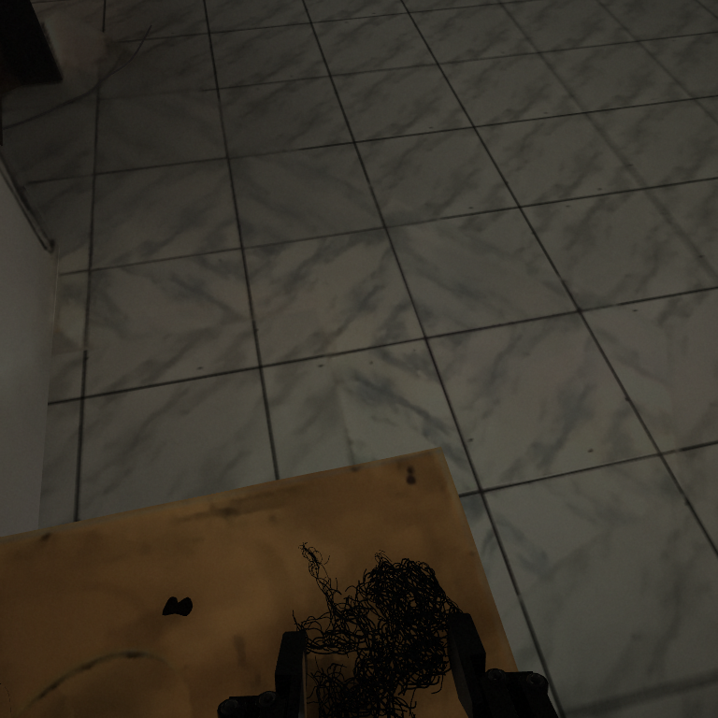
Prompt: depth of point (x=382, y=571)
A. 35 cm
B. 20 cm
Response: B

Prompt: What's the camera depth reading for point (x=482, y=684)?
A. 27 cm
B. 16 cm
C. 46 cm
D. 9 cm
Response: B

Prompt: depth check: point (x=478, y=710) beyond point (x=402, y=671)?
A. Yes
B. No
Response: B

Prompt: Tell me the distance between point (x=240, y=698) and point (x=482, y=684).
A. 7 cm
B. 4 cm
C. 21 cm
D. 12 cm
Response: A

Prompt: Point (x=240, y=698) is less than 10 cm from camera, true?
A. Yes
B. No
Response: B

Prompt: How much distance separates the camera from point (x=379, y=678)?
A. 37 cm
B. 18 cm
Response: B

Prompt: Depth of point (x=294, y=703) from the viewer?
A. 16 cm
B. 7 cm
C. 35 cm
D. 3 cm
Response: A

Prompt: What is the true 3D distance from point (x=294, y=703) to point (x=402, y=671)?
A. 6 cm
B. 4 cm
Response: B

